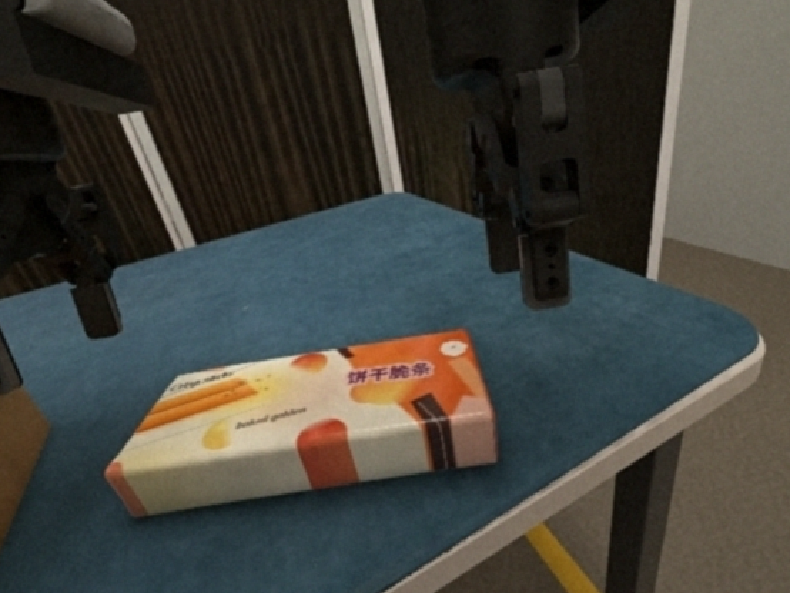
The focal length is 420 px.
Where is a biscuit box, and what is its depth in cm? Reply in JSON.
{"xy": [421, 411], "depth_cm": 24.2}
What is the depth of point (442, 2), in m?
0.191
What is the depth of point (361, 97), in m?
0.853
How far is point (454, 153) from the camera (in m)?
0.885
